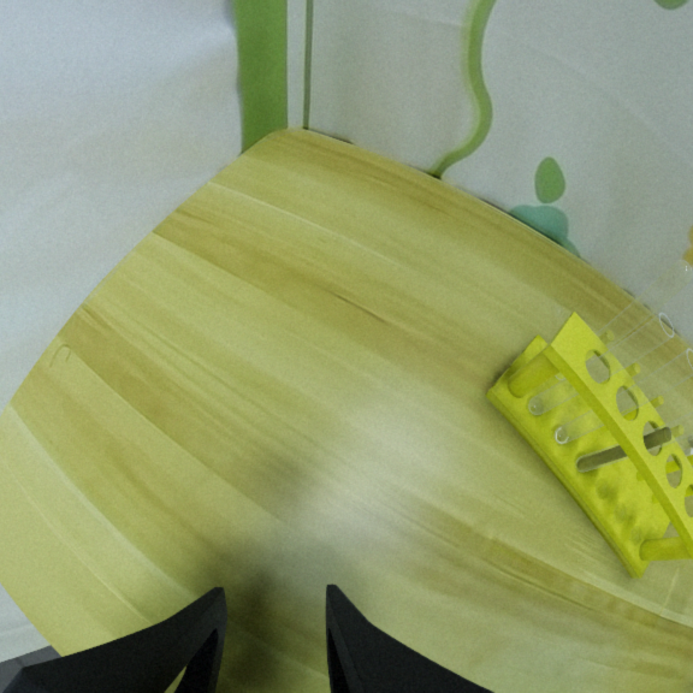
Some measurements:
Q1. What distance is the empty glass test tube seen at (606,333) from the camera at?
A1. 186 mm

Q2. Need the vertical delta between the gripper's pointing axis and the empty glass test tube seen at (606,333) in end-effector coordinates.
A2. up 87 mm

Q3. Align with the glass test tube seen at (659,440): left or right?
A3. right

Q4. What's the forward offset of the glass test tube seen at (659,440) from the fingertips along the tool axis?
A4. 45 mm

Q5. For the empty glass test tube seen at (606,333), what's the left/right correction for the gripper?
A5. right 213 mm

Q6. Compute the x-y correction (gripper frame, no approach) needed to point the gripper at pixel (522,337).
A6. right 200 mm and up 83 mm

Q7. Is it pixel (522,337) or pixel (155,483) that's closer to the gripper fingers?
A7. pixel (155,483)

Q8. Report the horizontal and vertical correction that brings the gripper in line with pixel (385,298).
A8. right 77 mm and up 114 mm

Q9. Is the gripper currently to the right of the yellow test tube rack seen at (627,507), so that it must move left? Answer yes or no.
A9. no

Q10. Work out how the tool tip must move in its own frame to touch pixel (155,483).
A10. left 96 mm, down 20 mm and forward 133 mm

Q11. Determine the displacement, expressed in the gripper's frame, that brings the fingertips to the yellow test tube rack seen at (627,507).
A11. right 277 mm, down 55 mm and forward 96 mm

